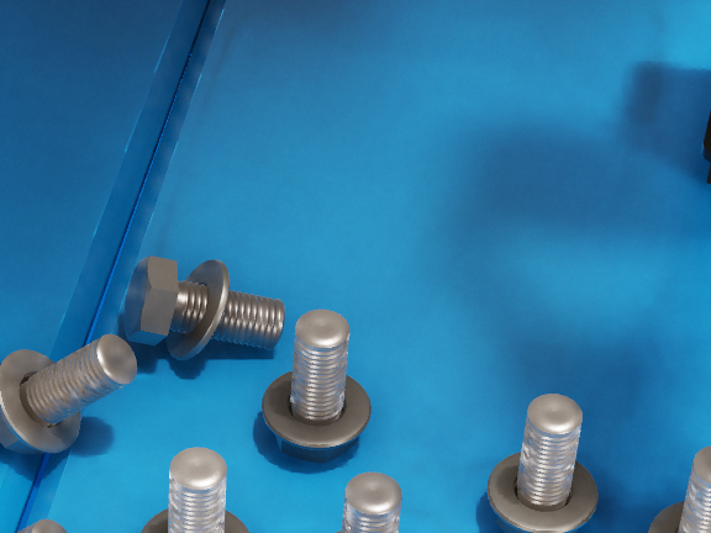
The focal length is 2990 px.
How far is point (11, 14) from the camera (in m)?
1.038
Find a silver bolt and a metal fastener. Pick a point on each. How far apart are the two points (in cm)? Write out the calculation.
Silver bolt: at (320, 369), depth ~ 87.9 cm
Metal fastener: at (285, 420), depth ~ 89.5 cm
Gap across the image ~ 1.9 cm
Depth gap = 89.5 - 87.9 = 1.6 cm
Straight-line distance = sqrt(gap across the image**2 + depth gap**2) = sqrt(1.9**2 + 1.6**2) = 2.5 cm
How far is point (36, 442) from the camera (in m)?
0.884
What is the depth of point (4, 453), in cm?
89.4
